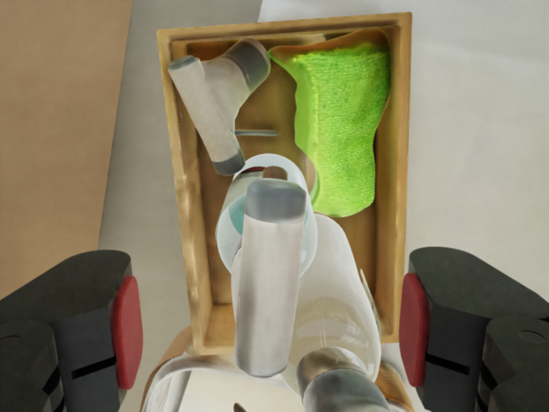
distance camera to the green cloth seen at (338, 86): 29.3 centimetres
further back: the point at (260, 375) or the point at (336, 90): The point at (336, 90)
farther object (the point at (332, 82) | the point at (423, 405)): The point at (332, 82)
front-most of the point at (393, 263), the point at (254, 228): The point at (254, 228)
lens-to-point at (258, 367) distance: 18.5 centimetres
